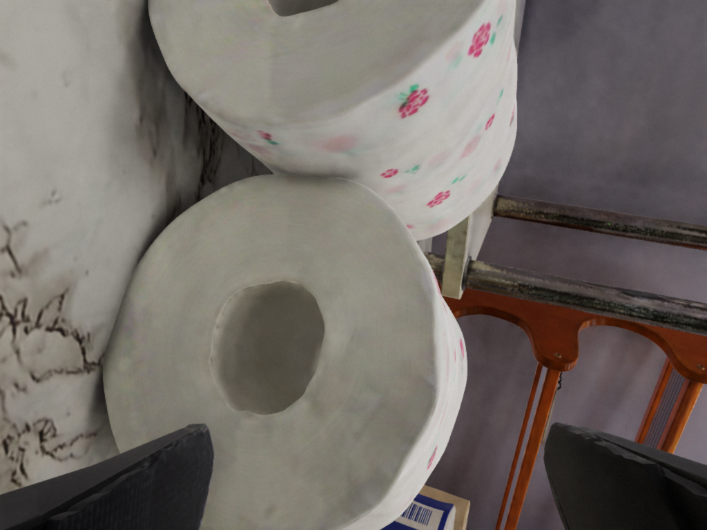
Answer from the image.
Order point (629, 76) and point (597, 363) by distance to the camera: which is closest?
Looks like point (629, 76).
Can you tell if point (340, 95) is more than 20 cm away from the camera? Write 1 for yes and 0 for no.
0
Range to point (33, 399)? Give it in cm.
The camera is 15.4 cm from point (33, 399).
